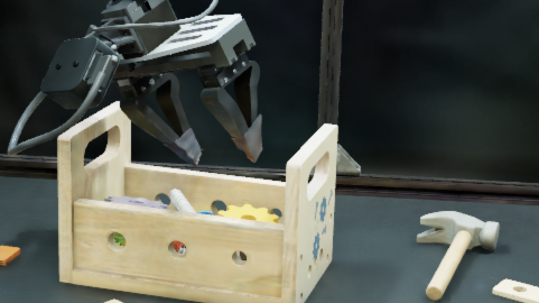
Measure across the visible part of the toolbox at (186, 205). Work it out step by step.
True size ~ 23.4 cm
Endpoints: (58, 192), (333, 222)
Size in pixels = sqrt((333 - 58)**2 + (222 - 192)**2) = 277 px
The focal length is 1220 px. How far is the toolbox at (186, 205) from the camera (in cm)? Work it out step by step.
Depth = focal length * true size / size in pixels = 1220 * 23.4 / 277 = 103.1 cm
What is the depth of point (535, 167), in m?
1.30
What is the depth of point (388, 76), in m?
1.27
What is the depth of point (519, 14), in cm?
124.3
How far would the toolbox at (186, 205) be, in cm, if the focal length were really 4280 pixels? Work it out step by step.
Depth = focal length * true size / size in pixels = 4280 * 23.4 / 277 = 361.6 cm
